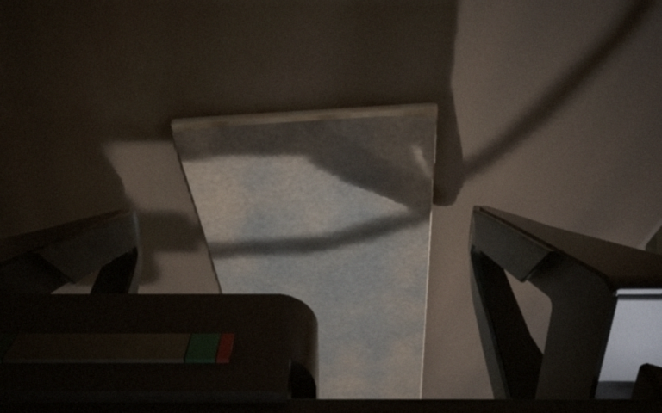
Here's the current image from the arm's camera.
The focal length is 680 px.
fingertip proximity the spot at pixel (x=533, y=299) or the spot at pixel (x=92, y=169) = spot at pixel (x=92, y=169)
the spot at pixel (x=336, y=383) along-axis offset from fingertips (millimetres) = 39
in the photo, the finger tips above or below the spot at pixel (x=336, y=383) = above
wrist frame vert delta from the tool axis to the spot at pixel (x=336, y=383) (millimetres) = 86 down
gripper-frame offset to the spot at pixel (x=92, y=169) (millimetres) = 56 left, 16 up, 7 forward
